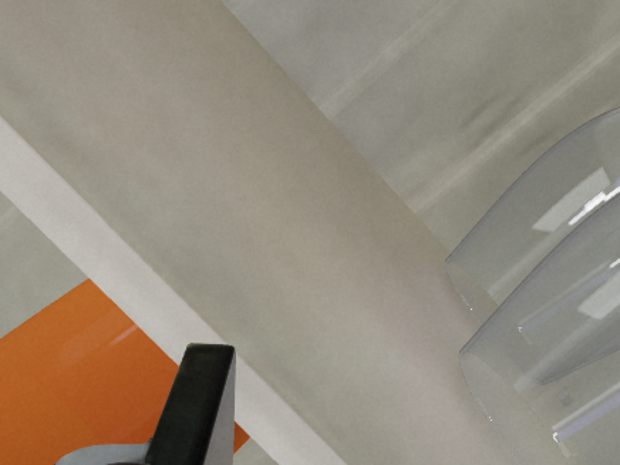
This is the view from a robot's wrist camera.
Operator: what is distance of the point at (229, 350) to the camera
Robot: Approx. 5.9 inches
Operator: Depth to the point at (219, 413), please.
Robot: Approx. 5.3 inches
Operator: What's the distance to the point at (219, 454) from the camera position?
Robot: Approx. 5.5 inches
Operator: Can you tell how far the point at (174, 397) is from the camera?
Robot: Approx. 5.3 inches
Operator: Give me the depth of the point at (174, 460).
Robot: Approx. 4.8 inches
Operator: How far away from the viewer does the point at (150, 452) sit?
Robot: Approx. 4.8 inches
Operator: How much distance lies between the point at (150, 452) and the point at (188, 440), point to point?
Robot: Approx. 0.2 inches
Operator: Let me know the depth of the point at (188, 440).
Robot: Approx. 4.9 inches
